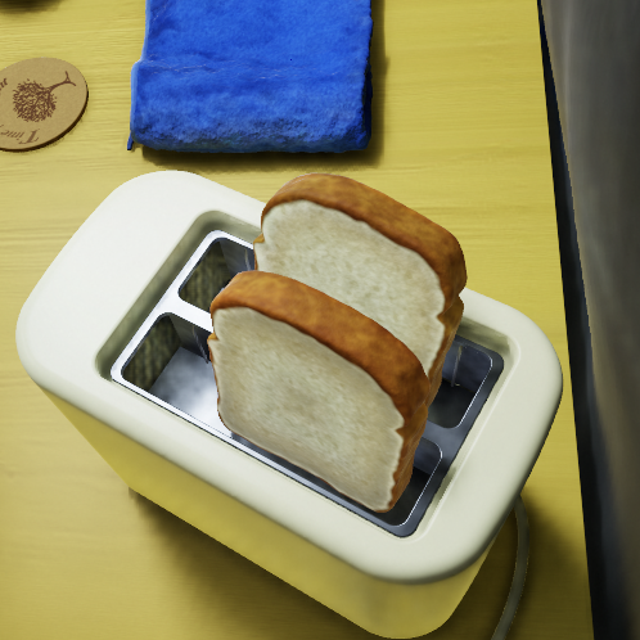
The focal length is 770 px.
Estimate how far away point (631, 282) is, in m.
0.255
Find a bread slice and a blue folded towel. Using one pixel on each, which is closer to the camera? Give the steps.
Bread slice: pixel (334, 365), depth: about 26.2 cm
Blue folded towel: pixel (247, 16), depth: about 58.0 cm
Compare the depths: 26.2 < 58.0
Closer to the camera: bread slice
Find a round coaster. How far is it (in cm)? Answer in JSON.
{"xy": [40, 111], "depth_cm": 60.4}
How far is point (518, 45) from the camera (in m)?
0.569
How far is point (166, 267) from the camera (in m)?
0.341
